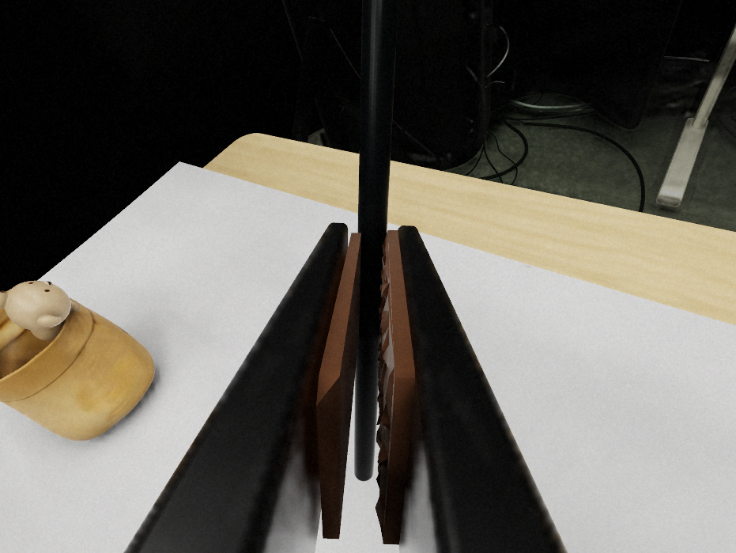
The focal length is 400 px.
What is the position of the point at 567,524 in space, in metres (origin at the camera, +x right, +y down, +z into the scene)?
(0.092, 0.115, 0.184)

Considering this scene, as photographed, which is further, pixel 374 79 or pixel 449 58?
pixel 449 58

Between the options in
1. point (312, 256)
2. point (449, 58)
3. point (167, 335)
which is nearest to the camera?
point (312, 256)

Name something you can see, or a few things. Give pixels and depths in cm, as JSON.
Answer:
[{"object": "brown sack shaped holder", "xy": [111, 372], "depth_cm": 25.0}]

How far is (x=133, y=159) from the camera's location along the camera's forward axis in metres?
1.203

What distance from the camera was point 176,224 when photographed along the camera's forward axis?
39.9 cm

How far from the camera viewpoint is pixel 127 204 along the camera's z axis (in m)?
1.251

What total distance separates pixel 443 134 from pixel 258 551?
143.5 cm

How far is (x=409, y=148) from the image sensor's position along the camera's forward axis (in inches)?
55.39

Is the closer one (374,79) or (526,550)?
(526,550)

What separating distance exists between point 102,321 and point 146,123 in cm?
119.3

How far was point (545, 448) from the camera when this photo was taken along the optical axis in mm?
206

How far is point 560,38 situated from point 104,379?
1.730m

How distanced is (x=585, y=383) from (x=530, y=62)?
1.652m

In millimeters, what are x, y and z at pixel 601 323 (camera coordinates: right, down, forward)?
(140, 28, 241)

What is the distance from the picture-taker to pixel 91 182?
3.774 feet

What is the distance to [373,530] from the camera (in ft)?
0.656

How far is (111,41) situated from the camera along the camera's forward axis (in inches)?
43.22
